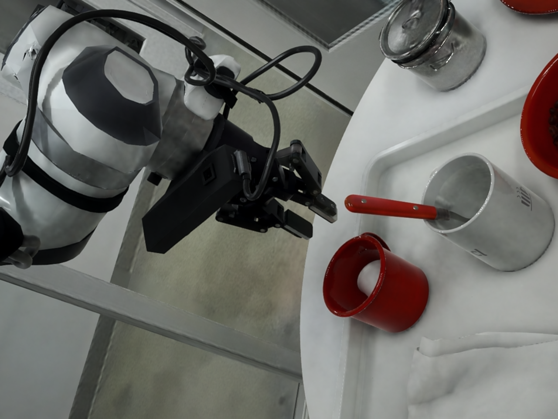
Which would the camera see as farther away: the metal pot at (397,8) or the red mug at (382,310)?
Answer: The metal pot
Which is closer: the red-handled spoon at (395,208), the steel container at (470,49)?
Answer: The red-handled spoon
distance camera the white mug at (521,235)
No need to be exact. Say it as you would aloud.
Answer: Twenty-three inches
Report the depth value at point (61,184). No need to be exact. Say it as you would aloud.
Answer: Nineteen inches
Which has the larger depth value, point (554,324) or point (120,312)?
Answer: Point (120,312)
